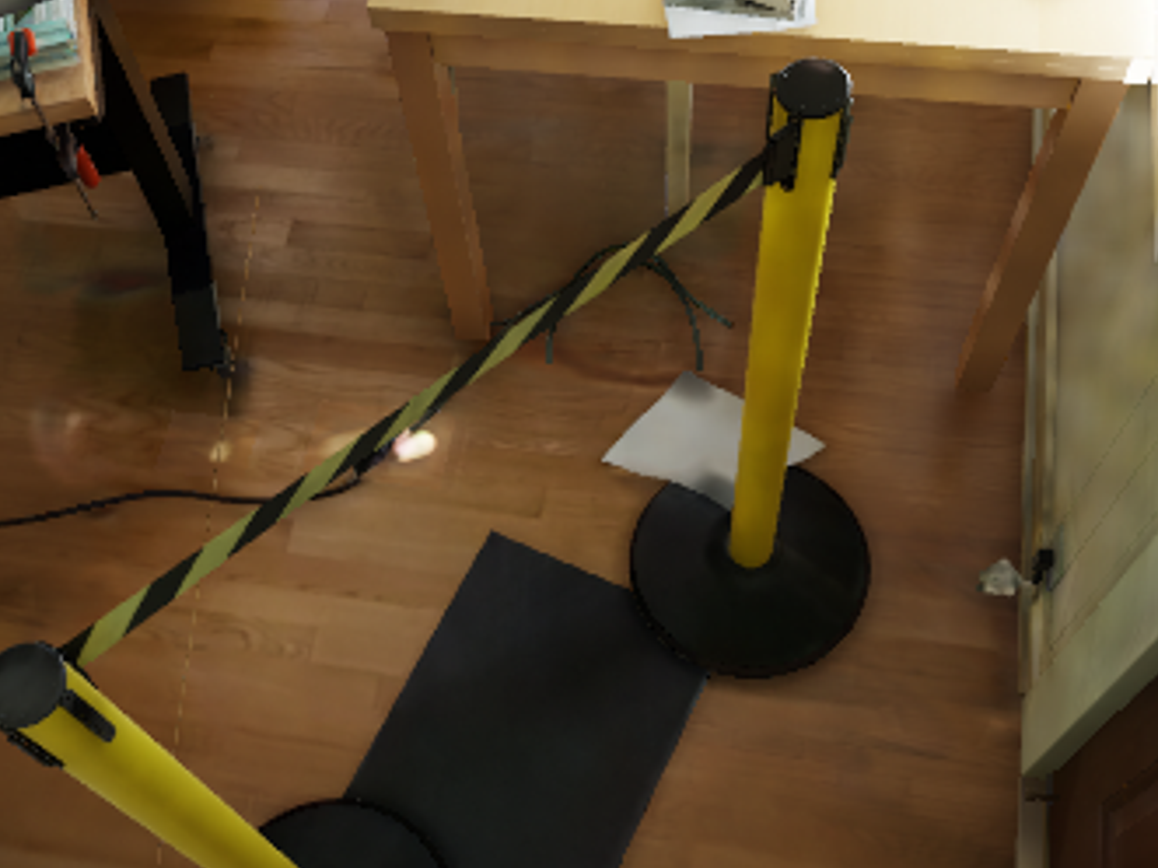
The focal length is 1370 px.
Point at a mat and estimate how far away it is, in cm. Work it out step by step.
Position in the image: (519, 659)
Endpoints: (396, 699), (640, 821)
Size in pixels = sqrt((640 - 396)**2 + (821 - 699)**2) = 273 px
True size ~ 39.6 cm
Distance from the camera = focal length * true size / size in pixels = 1370 * 39.6 / 273 = 198.7 cm
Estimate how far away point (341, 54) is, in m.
2.576
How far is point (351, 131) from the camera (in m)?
2.493
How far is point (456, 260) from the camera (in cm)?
207.5
